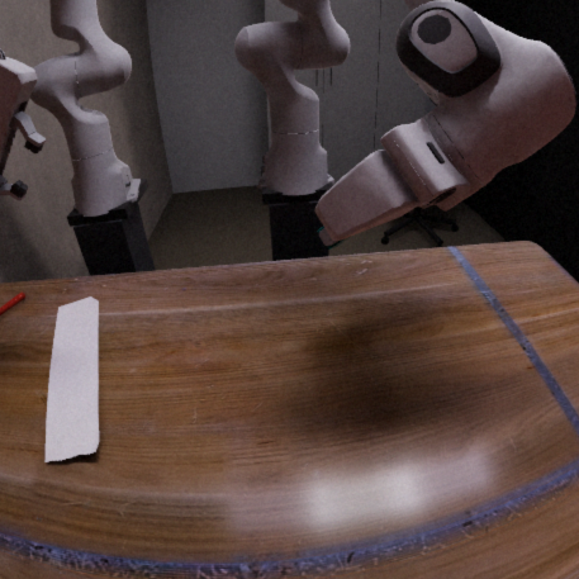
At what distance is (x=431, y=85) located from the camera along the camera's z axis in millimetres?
259

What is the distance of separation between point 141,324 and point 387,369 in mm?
350

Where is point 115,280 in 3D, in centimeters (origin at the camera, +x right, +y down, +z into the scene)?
(-31.0, -1.1, 59.1)

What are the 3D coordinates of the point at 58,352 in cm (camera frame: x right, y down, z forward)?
(-34.0, 9.9, 45.1)

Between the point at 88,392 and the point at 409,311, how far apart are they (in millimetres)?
456

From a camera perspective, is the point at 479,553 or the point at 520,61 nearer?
the point at 520,61

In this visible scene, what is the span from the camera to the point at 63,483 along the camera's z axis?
301mm

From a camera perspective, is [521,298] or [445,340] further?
[521,298]

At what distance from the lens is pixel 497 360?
41.1cm

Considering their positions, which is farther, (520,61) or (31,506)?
(31,506)

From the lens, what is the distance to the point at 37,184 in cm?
113.5

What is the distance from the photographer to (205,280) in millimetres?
582

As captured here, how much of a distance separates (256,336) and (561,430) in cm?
40.8

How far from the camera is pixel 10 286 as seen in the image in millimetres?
584

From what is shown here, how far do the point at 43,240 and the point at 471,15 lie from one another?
150.3cm

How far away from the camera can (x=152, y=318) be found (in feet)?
1.679

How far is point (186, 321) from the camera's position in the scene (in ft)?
1.661
